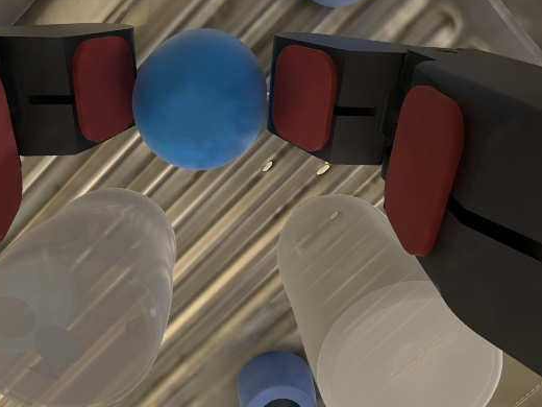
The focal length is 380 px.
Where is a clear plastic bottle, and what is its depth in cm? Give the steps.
Location: (78, 296)
Edge pixels: (18, 239), (149, 370)
Size in pixels = sqrt((149 - 18)^2 + (370 - 239)^2) = 185 px
Real size ≈ 5.5 cm
Depth = focal length * real size / size in pixels = 380 * 5.5 / 185 = 11.3 cm
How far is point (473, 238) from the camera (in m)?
0.07
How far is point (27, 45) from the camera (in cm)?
11.2
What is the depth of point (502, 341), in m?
0.07
